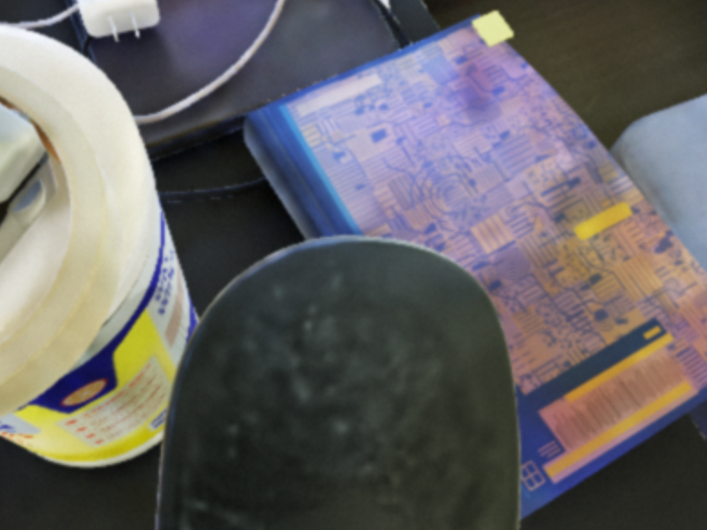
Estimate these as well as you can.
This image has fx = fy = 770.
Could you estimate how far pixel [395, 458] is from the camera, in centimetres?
14.5 cm.

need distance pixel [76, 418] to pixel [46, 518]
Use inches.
4.9 in.

